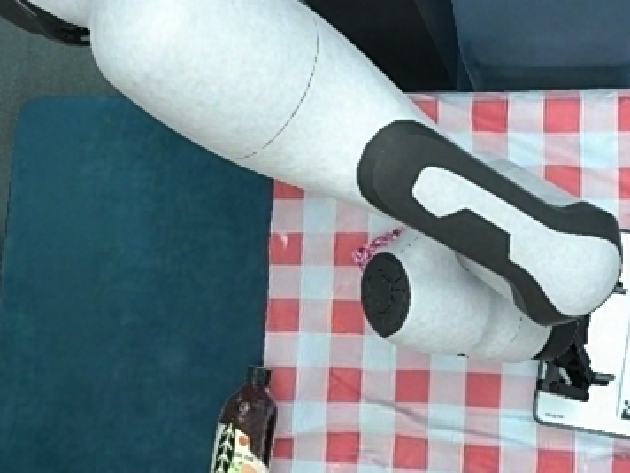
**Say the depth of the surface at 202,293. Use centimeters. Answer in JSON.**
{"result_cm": 111.6}

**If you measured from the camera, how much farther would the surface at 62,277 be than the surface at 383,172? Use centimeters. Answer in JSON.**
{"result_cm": 61.5}

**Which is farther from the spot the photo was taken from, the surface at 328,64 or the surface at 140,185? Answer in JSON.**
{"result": "surface at 140,185"}

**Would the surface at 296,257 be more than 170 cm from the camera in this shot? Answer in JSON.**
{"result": false}

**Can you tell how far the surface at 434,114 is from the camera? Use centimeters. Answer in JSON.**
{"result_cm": 105.9}

